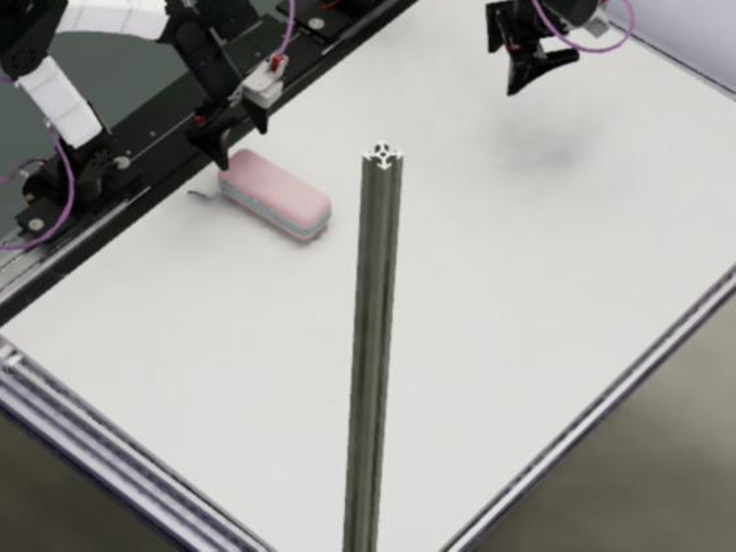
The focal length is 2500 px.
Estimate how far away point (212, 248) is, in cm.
365.3
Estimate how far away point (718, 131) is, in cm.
382.2
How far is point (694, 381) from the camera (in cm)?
445.8
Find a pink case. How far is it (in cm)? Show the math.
Location: (249, 185)
Edge pixels: (255, 211), (275, 164)
Size in the image = √((275 - 255)² + (211 - 164)²) = 51 px
Actual size ≈ 7.6 cm
Distance = focal length × actual size / size in the image = 2500 × 7.6 / 51 = 372.5 cm
